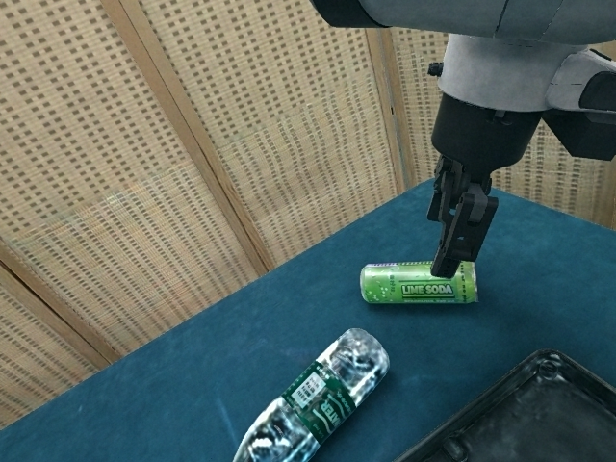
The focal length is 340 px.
The z-distance from the camera to the clear plastic bottle seen at x=343, y=360 is 14 inches.
The z-distance from the camera to the surface at x=9, y=28 is 23 inches.
The z-distance from the camera to the surface at x=313, y=433 is 13 inches.
The z-distance from the camera to the surface at x=218, y=132 is 32 inches.
The z-distance from the camera to the surface at x=401, y=192 is 42 inches.
The z-distance from the camera to the surface at x=86, y=183 is 29 inches.
As for the surface at x=574, y=183 and the surface at x=368, y=23, the farther away is the surface at x=574, y=183.
